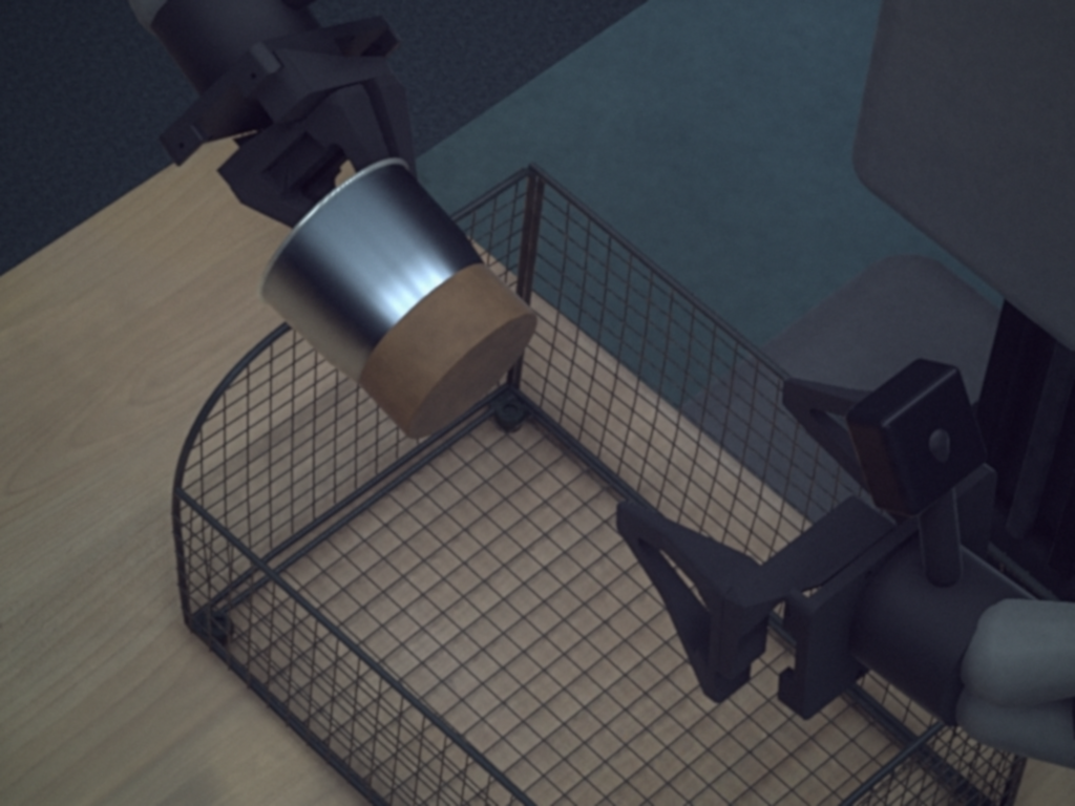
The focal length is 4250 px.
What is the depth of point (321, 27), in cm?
170.0
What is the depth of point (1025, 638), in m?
1.52
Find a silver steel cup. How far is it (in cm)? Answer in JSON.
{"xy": [351, 272], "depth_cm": 162.2}
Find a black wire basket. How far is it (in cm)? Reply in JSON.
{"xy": [507, 404], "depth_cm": 194.8}
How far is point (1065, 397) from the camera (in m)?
2.23
